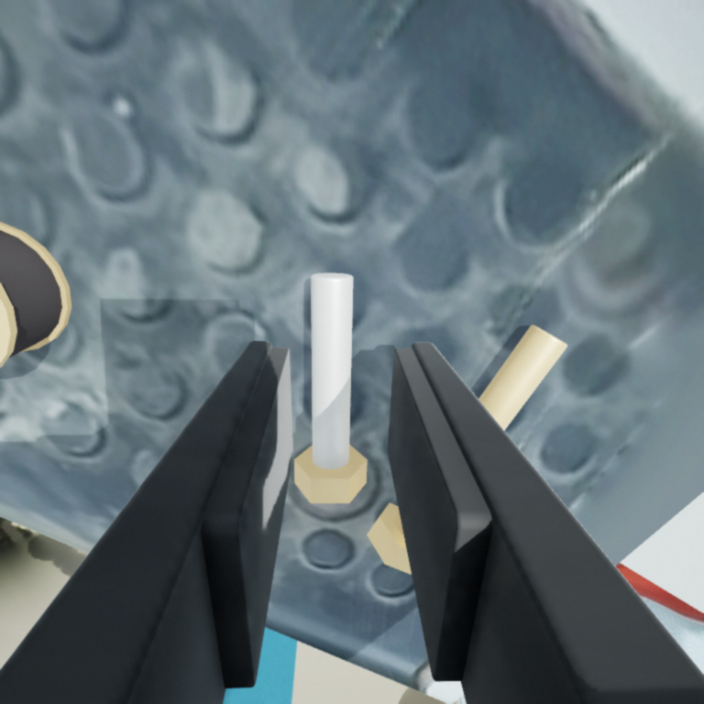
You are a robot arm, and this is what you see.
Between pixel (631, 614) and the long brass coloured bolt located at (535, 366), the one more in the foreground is pixel (631, 614).
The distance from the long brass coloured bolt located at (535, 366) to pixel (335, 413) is 4.1cm.
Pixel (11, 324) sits 6.6cm from the camera.
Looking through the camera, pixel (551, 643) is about 2.5cm away.
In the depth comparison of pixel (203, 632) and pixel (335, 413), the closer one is pixel (203, 632).
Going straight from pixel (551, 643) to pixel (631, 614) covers 0.6cm.
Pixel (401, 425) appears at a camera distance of 6.3cm.
